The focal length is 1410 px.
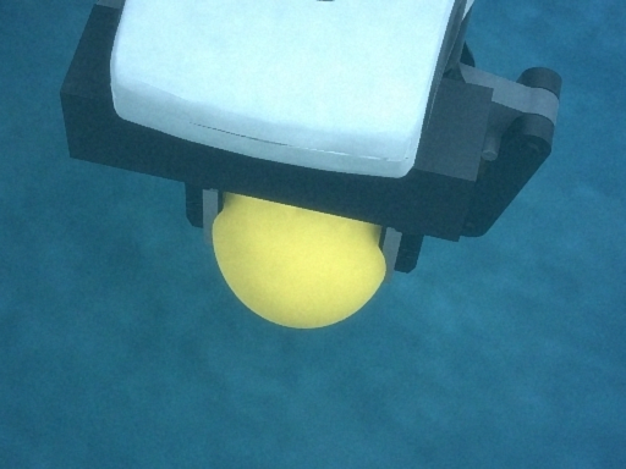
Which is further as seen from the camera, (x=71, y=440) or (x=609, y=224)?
(x=609, y=224)

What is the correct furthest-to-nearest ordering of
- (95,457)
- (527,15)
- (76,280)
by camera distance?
(527,15), (76,280), (95,457)

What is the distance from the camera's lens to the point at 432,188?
0.298m

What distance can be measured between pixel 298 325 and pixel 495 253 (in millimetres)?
123

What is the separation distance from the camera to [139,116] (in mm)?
284

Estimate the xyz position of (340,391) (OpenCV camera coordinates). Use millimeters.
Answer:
(10, 59, 525)

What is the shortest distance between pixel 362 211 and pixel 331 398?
22.1 cm

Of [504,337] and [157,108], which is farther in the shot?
[504,337]

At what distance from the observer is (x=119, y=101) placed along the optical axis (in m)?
0.282

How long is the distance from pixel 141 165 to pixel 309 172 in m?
0.040

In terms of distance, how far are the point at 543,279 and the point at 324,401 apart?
10.1cm

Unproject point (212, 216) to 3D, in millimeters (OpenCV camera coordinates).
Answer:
(-33, -6, 460)

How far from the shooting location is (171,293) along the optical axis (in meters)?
0.544

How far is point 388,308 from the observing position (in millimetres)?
543

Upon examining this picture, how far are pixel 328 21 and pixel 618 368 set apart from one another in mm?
295

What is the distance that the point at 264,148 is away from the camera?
11.05 inches

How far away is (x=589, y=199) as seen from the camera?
1.869 ft

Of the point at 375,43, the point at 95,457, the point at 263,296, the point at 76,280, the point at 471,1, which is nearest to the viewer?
the point at 375,43

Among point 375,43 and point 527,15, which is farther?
point 527,15

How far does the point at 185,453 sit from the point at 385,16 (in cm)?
27.1

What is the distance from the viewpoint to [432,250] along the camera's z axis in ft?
1.824

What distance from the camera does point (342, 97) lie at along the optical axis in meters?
0.273

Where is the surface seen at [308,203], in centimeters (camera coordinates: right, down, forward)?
(-0.1, -0.7, 31.4)
